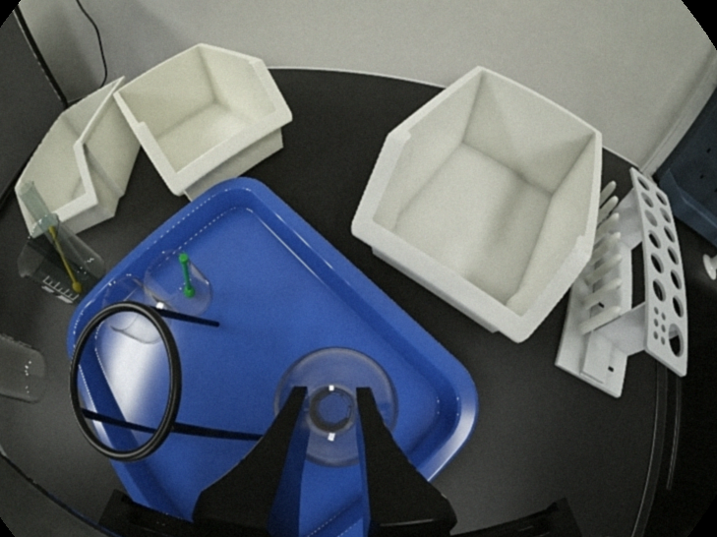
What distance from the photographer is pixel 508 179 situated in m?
0.33

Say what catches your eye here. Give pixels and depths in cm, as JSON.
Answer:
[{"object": "clear beaker", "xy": [29, 359], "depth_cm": 17.3}, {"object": "white bin", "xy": [182, 132], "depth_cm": 37.3}, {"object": "white test tube rack", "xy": [599, 284], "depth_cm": 25.4}, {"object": "black tripod stand", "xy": [170, 418], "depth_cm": 9.4}]

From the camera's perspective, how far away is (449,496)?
0.18 meters

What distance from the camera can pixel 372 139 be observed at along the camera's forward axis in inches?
13.99

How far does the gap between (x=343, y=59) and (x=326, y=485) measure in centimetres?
59.3

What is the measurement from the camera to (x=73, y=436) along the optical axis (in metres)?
0.17

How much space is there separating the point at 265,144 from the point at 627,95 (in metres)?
0.59

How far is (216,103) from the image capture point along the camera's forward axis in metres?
0.41

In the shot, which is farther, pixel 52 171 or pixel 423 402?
pixel 52 171

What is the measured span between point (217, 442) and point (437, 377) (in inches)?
7.23

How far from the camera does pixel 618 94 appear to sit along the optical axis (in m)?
0.30

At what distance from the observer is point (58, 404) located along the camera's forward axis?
7.26 inches

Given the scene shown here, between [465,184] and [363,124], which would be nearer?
[465,184]

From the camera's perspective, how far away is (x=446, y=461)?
0.555 feet

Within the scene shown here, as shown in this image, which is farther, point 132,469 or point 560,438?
point 560,438

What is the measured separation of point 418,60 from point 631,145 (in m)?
0.44

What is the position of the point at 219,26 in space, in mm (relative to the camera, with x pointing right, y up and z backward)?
(-264, 471, -389)

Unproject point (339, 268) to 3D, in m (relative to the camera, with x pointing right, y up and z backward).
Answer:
(-0.015, 0.000, -0.238)
